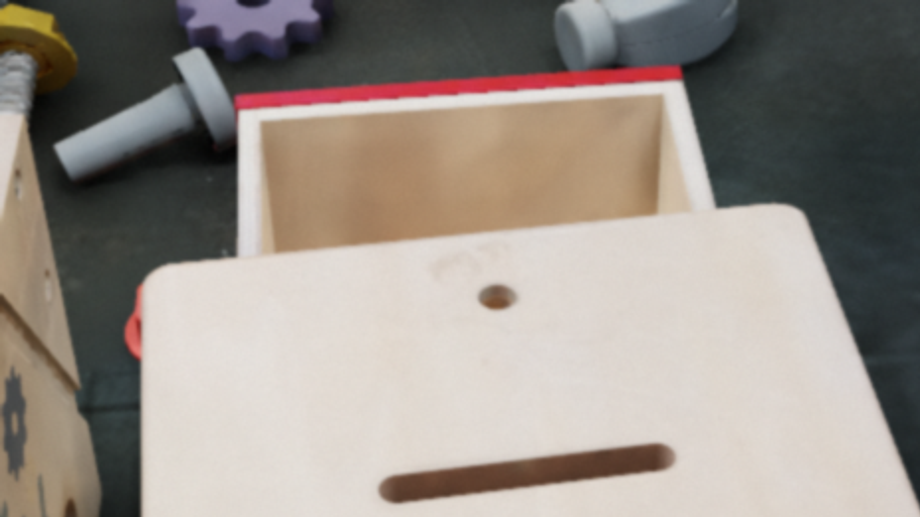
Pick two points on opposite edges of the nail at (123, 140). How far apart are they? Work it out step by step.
Physical span ~ 5.6 cm
Endpoints: (65, 170), (225, 90)
Apparent span = sqrt((225 - 65)**2 + (170 - 90)**2) = 179 px
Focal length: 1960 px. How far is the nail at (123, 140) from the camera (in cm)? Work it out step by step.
Depth = focal length * physical span / apparent span = 1960 * 5.6 / 179 = 61.3 cm
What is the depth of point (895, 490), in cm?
38.6
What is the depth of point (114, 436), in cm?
54.4
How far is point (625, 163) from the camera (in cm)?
51.9
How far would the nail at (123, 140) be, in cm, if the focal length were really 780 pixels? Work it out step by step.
Depth = focal length * physical span / apparent span = 780 * 5.6 / 179 = 24.4 cm
